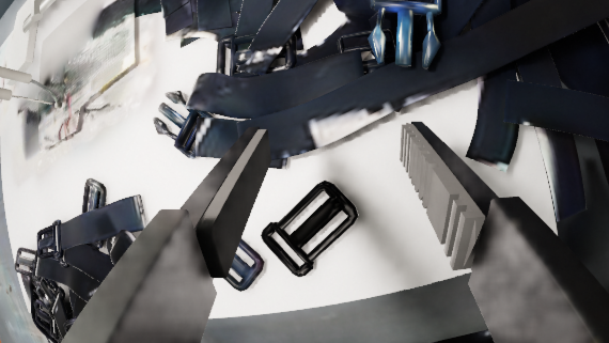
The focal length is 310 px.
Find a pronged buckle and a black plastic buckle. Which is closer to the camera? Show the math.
Pronged buckle: pixel (428, 51), depth ≈ 11.6 cm
Black plastic buckle: pixel (301, 232), depth ≈ 13.8 cm
Depths: 11.6 < 13.8
Answer: pronged buckle
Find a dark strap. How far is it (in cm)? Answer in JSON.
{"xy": [265, 102], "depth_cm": 14.1}
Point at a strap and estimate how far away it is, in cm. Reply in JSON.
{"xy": [97, 228], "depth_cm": 15.4}
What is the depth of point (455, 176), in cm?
6.2
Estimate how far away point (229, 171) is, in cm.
6.7
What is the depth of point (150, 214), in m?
0.157
